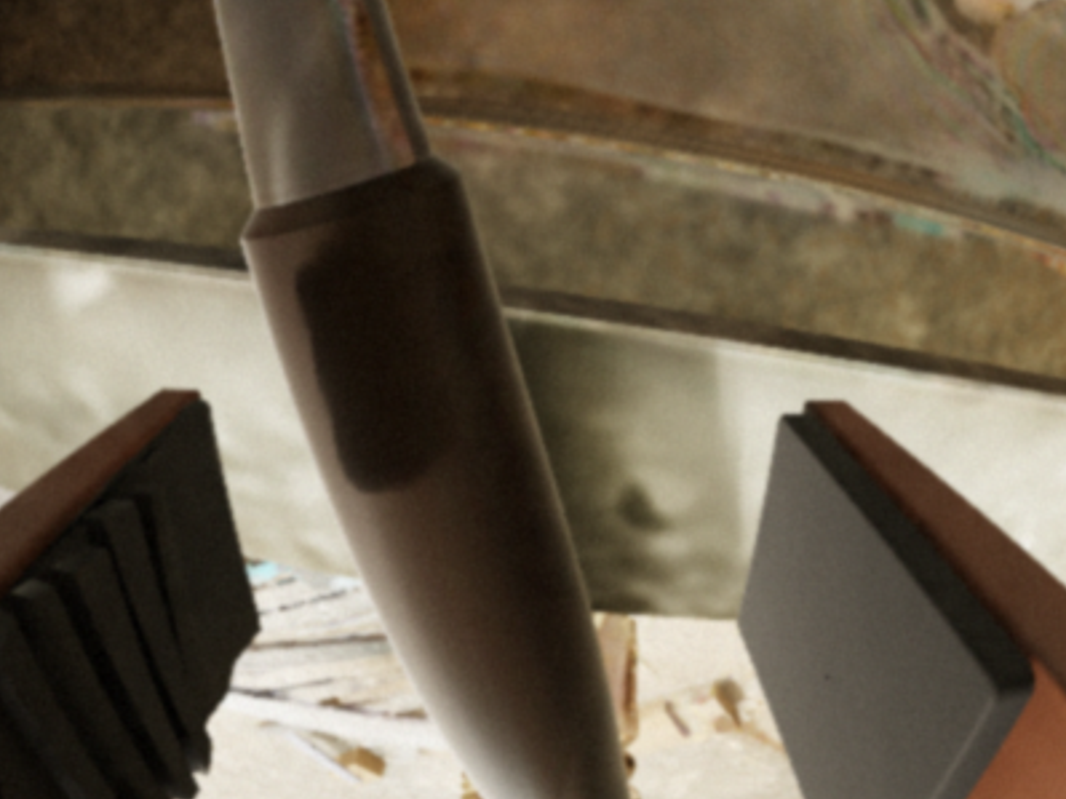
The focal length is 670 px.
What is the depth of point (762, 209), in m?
0.15
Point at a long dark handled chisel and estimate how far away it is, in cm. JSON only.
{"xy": [329, 113], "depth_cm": 5.9}
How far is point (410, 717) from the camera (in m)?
0.61
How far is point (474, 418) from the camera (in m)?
0.07
